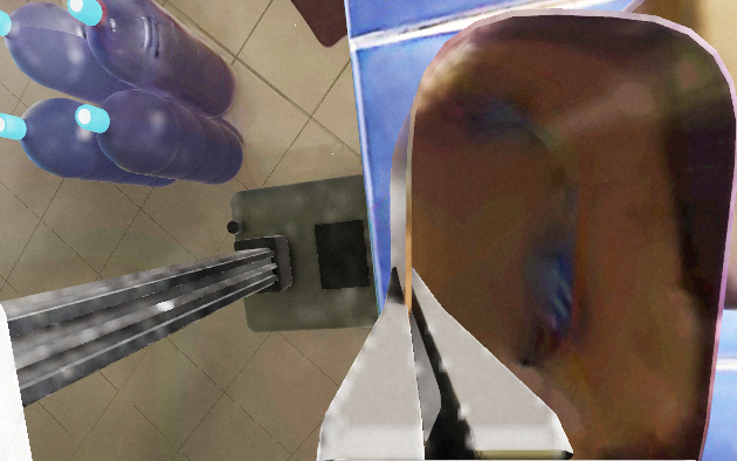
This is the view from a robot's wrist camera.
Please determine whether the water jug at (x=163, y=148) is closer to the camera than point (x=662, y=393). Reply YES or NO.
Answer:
NO
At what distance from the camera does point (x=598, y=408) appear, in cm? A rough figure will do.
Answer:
The depth is 14 cm.
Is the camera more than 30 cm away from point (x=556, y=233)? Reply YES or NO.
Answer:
NO
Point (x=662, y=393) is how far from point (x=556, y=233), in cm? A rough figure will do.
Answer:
Approximately 9 cm.
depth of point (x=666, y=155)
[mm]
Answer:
Somewhere near 113 mm.
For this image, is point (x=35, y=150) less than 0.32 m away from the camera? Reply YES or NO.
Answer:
NO
